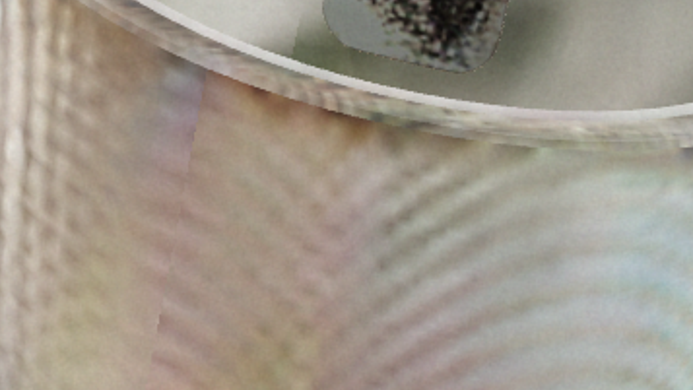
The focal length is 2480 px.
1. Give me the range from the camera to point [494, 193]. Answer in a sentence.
Point [494, 193] sits 0.217 m from the camera.
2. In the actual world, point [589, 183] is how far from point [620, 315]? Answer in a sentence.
Going straight from point [589, 183] to point [620, 315] covers 0.016 m.
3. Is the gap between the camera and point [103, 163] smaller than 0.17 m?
No.
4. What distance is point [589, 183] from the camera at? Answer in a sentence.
Point [589, 183] appears at a camera distance of 0.219 m.
